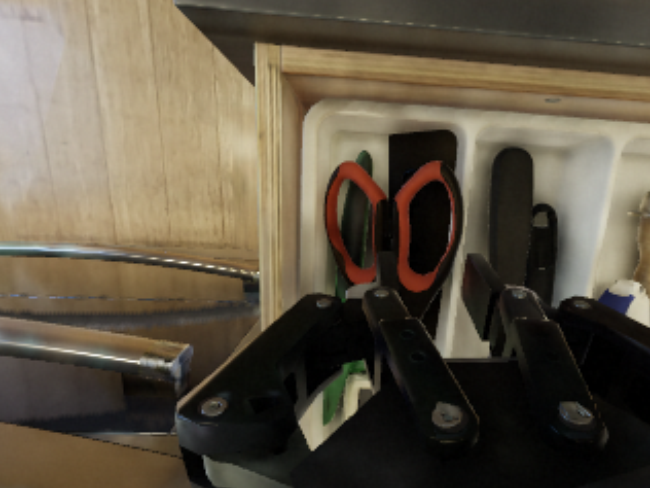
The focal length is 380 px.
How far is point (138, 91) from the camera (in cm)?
91.8
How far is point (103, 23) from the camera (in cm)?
87.9
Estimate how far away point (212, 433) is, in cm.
7.5
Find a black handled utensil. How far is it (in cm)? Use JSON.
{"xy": [507, 190], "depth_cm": 26.1}
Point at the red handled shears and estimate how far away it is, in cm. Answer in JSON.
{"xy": [416, 305], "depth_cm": 25.1}
